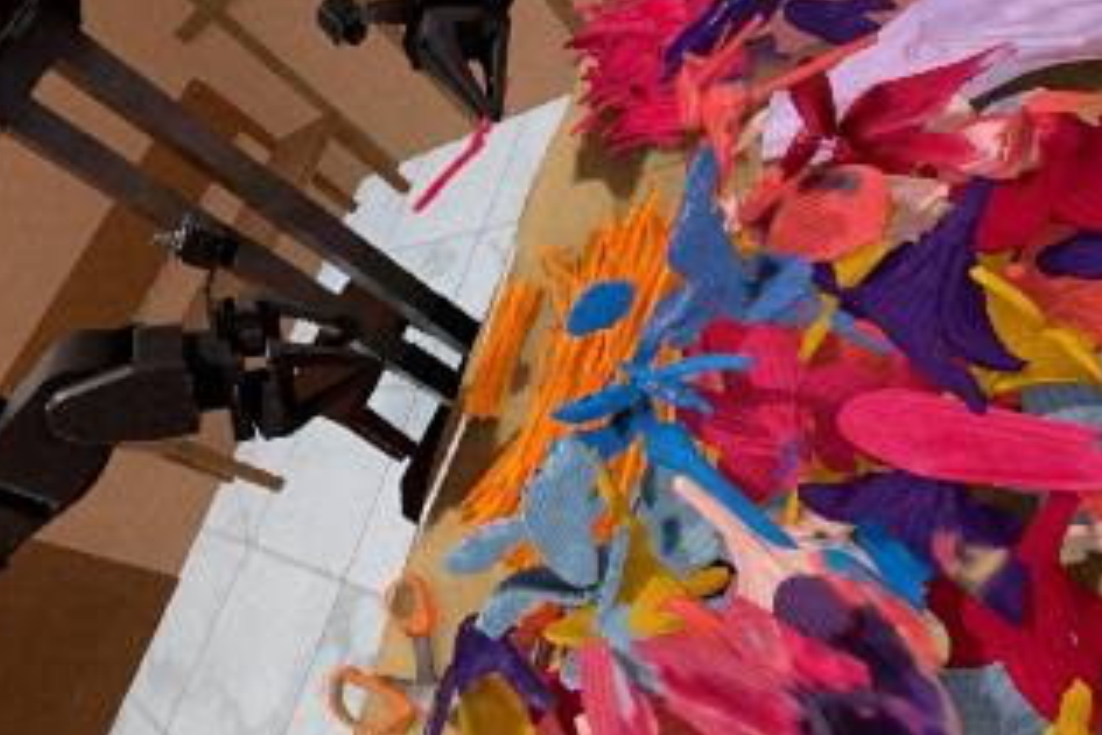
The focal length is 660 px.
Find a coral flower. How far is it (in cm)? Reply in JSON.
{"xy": [844, 208], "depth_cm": 33.5}
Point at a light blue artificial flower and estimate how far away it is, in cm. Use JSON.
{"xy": [578, 582], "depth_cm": 32.7}
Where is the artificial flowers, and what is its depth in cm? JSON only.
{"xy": [911, 722], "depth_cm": 25.0}
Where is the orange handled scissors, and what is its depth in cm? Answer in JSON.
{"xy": [407, 694], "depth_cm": 51.8}
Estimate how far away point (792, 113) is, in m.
0.493
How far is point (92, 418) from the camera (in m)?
0.404
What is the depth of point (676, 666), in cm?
28.5
